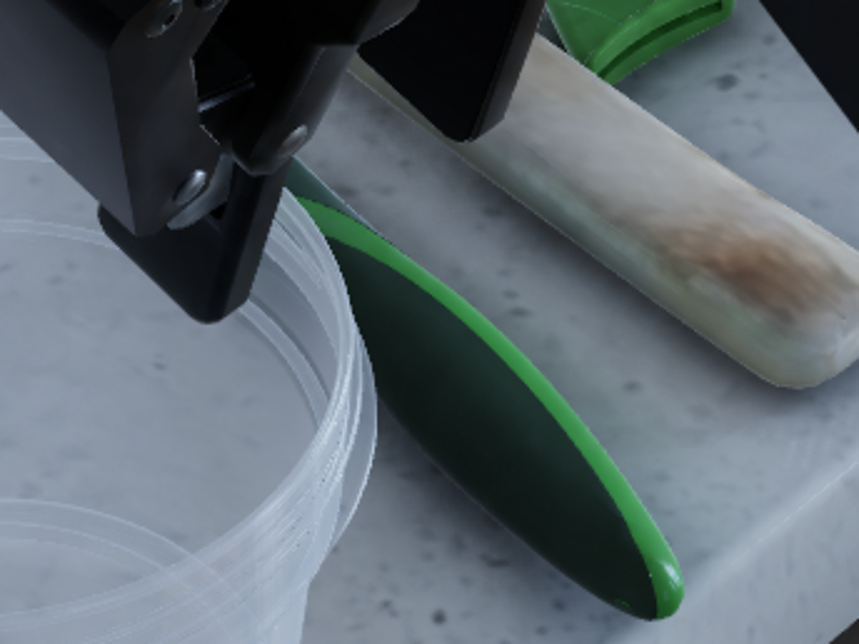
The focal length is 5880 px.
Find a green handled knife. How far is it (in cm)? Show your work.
Location: (408, 323)
Endpoints: (419, 448), (519, 349)
Size in pixels = sqrt((519 - 419)^2 + (448 - 349)^2) = 141 px
Real size: about 2.1 cm
Distance = focal length * real size / size in pixels = 5880 * 2.1 / 141 = 87.6 cm
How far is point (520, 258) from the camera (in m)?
0.91
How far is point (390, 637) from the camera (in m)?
0.85
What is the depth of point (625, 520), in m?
0.84
